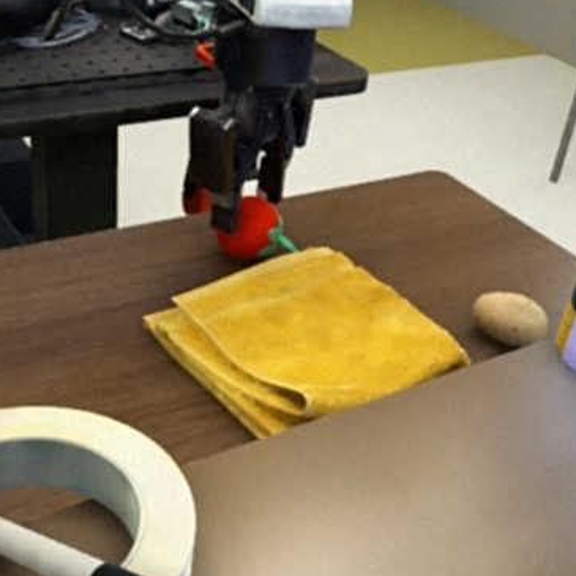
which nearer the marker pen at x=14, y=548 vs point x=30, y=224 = The marker pen at x=14, y=548
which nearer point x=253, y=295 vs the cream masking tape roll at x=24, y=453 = The cream masking tape roll at x=24, y=453
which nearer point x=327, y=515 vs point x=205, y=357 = Point x=327, y=515
